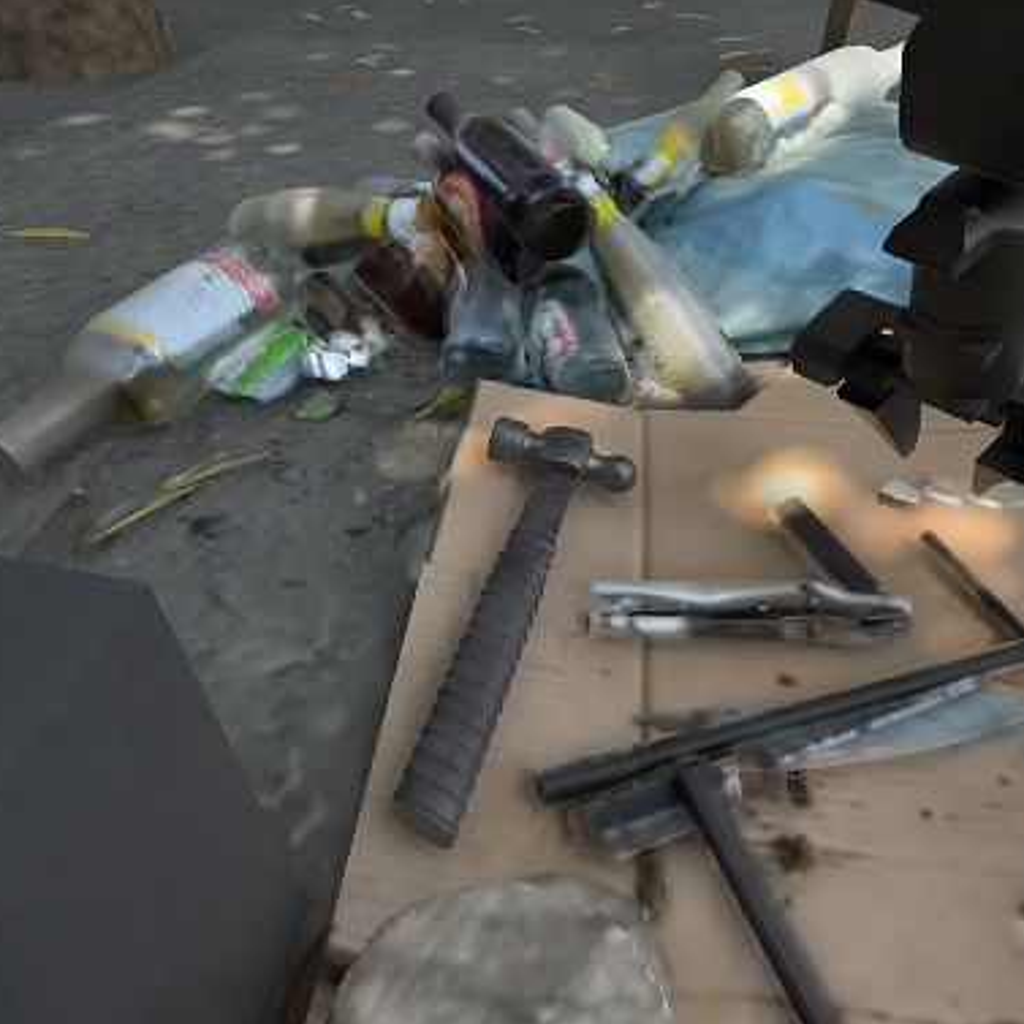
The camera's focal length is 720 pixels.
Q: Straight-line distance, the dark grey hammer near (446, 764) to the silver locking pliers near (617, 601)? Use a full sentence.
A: The silver locking pliers near (617, 601) lies at a distance from the dark grey hammer near (446, 764) of about 157 millimetres.
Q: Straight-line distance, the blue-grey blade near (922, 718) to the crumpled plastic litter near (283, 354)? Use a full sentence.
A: The crumpled plastic litter near (283, 354) lies at a distance from the blue-grey blade near (922, 718) of about 597 millimetres.
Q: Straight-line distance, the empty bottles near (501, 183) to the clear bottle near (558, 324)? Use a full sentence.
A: The clear bottle near (558, 324) lies at a distance from the empty bottles near (501, 183) of about 131 millimetres.
